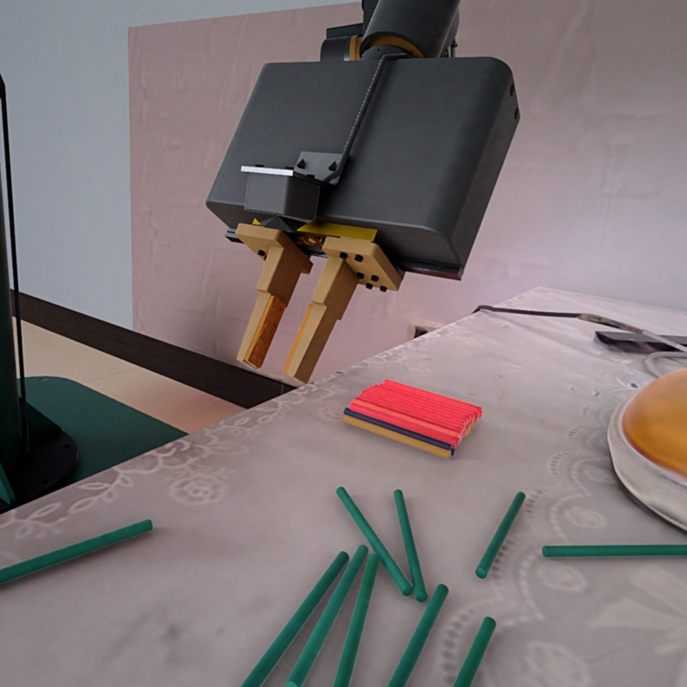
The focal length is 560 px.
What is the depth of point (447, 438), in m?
0.331
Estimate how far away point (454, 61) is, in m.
0.257
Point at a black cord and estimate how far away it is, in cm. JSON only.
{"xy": [520, 311], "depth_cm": 69.6}
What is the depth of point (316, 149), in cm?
27.4
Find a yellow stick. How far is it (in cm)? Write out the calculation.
Location: (354, 422)
Edges: (342, 418), (450, 454)
Span in pixels = √((450 - 342)² + (454 - 418)²) = 114 px
Physical span ≈ 7.5 cm
Depth = focal length × physical span / span in pixels = 560 × 7.5 / 114 = 36.8 cm
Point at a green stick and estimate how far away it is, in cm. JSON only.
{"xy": [4, 574], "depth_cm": 20.5}
